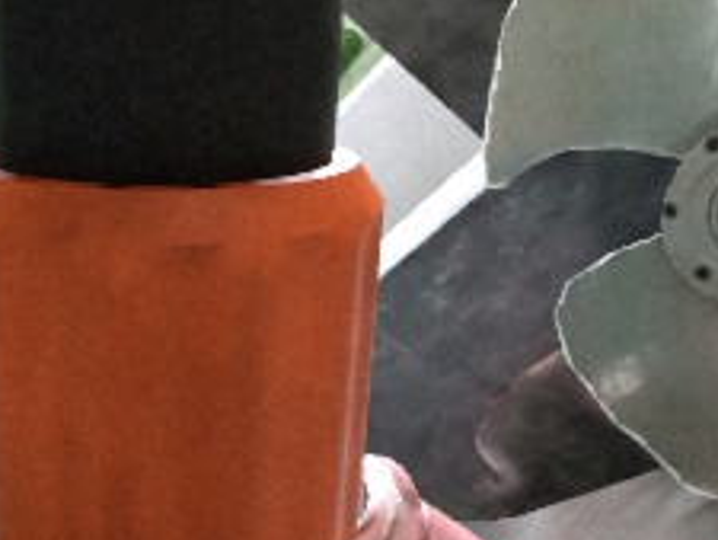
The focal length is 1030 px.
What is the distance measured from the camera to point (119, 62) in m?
0.107

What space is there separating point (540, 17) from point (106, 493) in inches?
25.41

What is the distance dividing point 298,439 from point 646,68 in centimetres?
60.0

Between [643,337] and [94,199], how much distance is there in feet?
2.130

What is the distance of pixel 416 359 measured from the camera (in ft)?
3.582

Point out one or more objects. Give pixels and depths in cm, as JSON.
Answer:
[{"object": "grey fan blade", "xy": [710, 43], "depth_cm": 66.6}]

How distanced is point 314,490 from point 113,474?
2.6 centimetres

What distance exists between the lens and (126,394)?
109mm

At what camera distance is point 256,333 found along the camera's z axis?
0.112 metres

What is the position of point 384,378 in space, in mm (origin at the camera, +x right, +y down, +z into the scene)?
(23, 115, 1119)

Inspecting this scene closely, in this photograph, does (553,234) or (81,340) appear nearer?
(81,340)

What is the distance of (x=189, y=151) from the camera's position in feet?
0.362

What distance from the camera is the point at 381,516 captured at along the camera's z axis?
1.547 feet

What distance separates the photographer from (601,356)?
2.505 ft

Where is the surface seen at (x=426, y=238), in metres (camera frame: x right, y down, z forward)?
(0.056, -0.028, 1.005)

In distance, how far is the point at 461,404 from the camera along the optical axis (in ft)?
3.644
